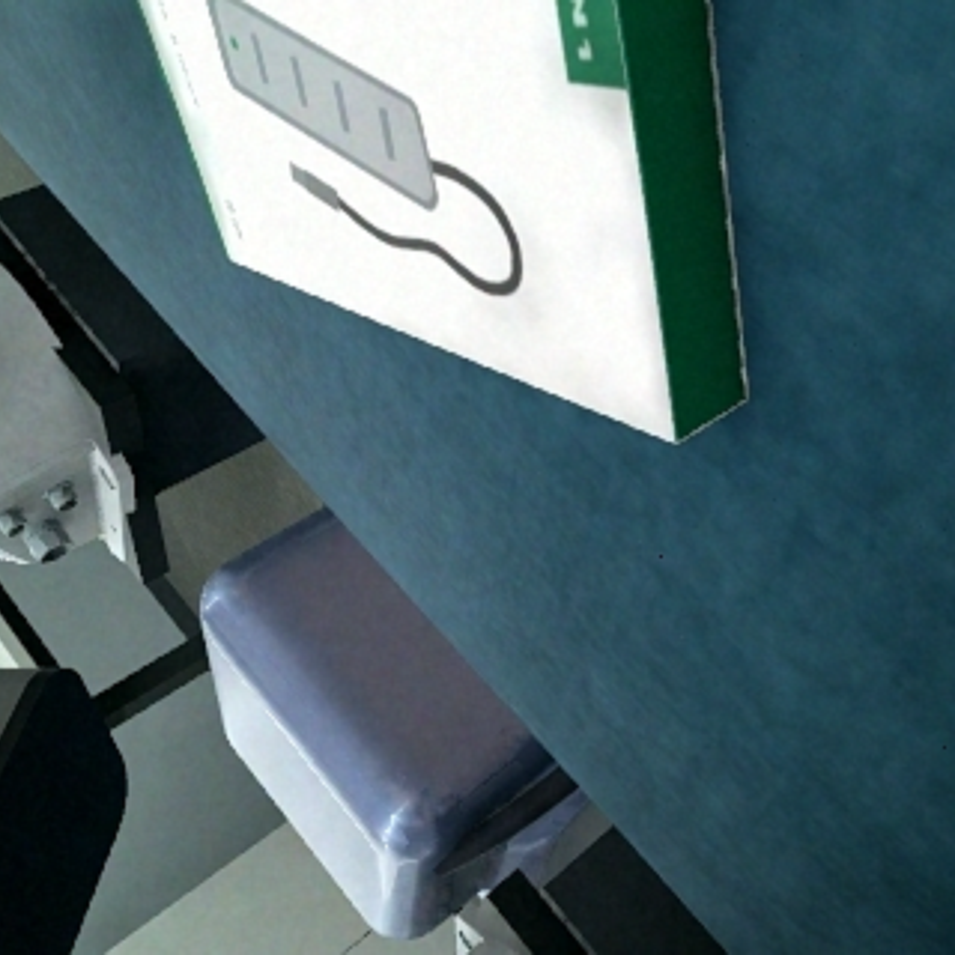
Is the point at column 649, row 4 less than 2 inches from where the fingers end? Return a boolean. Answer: False
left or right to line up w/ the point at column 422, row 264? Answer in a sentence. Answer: To grasp the point at column 422, row 264, the jaws have to slide left.
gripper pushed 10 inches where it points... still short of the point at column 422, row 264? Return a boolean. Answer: False
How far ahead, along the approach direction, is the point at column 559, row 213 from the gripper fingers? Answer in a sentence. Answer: In the gripper's forward direction, the gap from the tips to the point at column 559, row 213 measures 5 inches.
